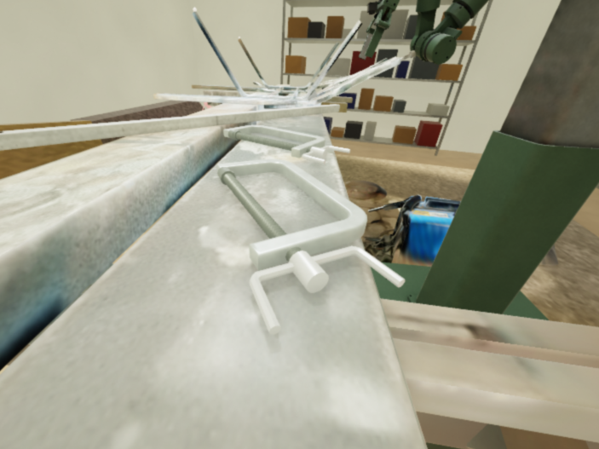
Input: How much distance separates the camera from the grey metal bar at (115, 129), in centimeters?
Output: That's 24.6 cm.
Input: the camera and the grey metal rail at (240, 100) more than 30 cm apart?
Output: Yes.
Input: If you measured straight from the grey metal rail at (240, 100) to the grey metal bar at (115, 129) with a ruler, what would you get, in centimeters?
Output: About 36.0 cm apart.
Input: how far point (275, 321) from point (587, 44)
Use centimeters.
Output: Roughly 64.8 cm.
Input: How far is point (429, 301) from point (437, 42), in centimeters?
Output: Approximately 73.9 cm.
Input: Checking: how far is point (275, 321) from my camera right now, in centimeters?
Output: About 6.9 cm from the camera.
